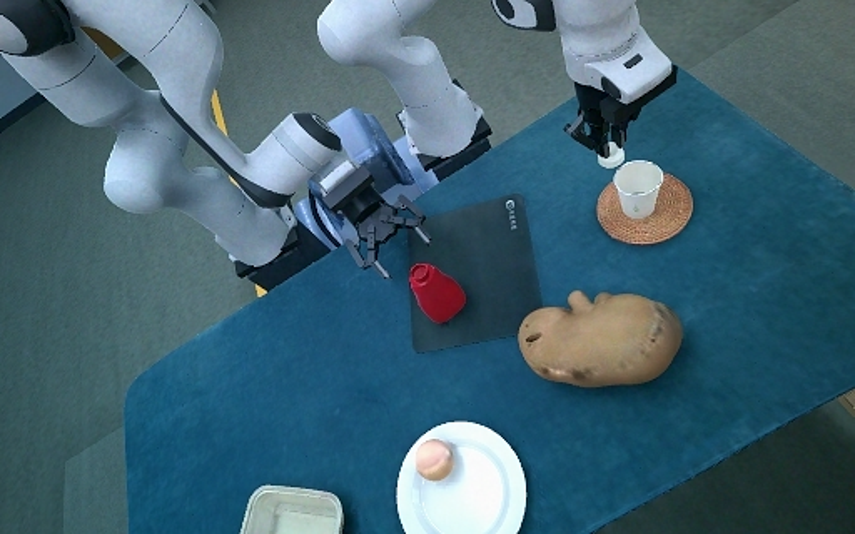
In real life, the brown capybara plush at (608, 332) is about 22.6 centimetres long.
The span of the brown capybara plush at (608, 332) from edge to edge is 14.1 centimetres.
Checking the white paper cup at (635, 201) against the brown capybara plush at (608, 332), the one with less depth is the brown capybara plush.
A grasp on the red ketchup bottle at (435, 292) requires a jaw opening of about 7.3 centimetres.
